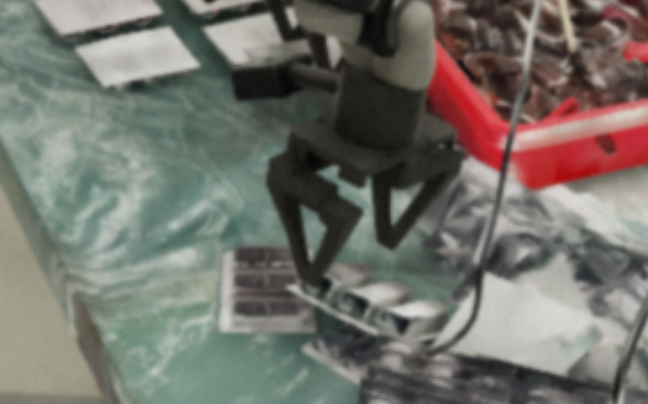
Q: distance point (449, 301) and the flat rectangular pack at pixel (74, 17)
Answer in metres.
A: A string stretched from point (449, 301) to the flat rectangular pack at pixel (74, 17) would measure 0.43 m.
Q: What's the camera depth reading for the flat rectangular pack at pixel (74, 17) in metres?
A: From where the picture was taken, the flat rectangular pack at pixel (74, 17) is about 1.62 m away.
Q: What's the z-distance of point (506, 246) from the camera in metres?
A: Point (506, 246) lies at roughly 1.37 m from the camera.
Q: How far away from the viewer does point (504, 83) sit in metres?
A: The distance from the camera to point (504, 83) is 1.50 m.
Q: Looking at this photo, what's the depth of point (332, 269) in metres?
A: Point (332, 269) sits 1.35 m from the camera.
